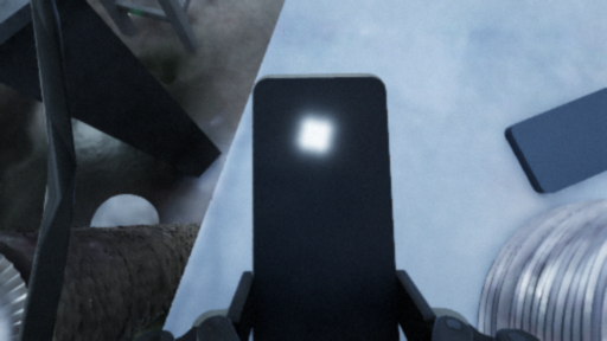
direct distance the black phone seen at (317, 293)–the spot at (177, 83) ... 44.2 inches
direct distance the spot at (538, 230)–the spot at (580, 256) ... 1.4 inches
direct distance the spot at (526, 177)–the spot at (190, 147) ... 29.3 inches
